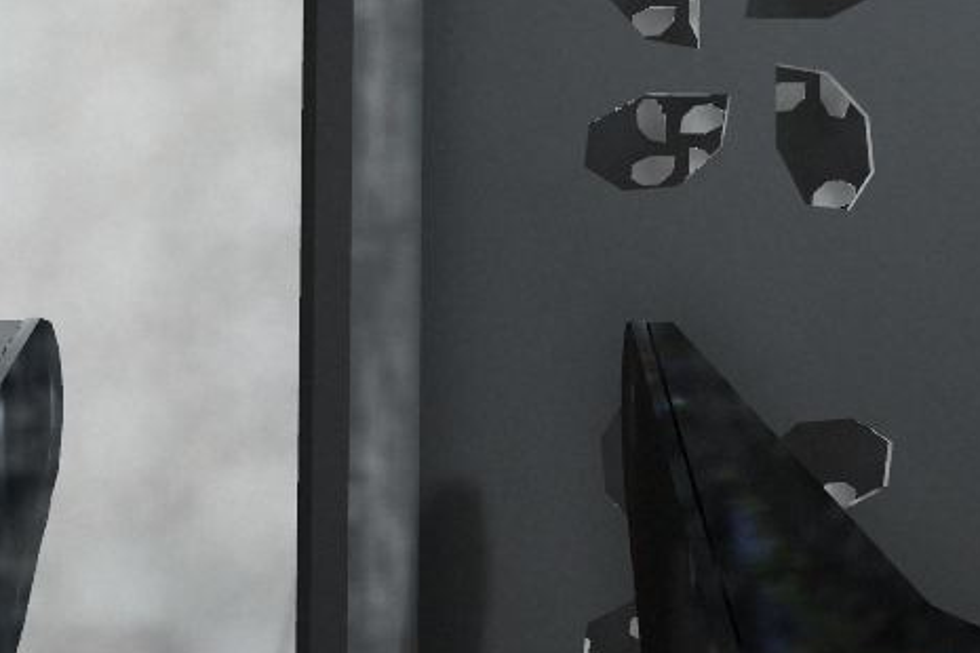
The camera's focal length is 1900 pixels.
Q: How far does the spot at pixel (x=608, y=283) lie from the point of view of this shot? Measure in m.
A: around 0.109 m
Q: Is the gripper currently to the right of the spot at pixel (x=608, y=283), so that it must move left? Write 1 for yes and 0 for no.
A: 0
